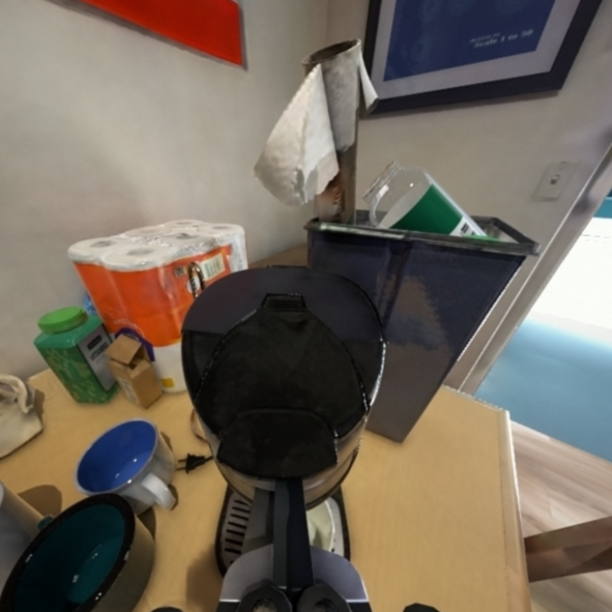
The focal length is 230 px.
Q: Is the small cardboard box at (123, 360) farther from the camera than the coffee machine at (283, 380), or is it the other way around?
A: the small cardboard box
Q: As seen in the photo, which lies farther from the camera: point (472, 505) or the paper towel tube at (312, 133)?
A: point (472, 505)
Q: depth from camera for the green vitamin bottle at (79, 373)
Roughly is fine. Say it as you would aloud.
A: thirty-seven centimetres
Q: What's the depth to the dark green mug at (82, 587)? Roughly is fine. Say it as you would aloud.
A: twenty-two centimetres
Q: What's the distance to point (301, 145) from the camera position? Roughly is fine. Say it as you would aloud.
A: eighteen centimetres
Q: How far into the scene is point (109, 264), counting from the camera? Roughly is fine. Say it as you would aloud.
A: thirty-one centimetres
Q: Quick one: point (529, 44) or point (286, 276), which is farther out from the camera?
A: point (529, 44)
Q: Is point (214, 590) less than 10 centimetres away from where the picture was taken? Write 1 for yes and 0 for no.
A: 0
